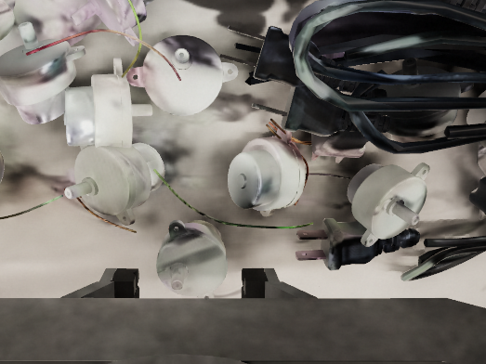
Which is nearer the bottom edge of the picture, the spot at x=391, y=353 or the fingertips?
The spot at x=391, y=353
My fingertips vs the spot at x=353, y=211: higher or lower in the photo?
Lower
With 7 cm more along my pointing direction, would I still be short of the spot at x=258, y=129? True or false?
False
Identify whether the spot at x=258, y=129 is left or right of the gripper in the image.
Right
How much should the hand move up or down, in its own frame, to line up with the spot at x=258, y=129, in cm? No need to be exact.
7 cm up
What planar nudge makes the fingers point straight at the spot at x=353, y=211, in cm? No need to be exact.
8 cm right, 3 cm up
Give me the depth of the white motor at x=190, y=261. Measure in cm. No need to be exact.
Approx. 21 cm
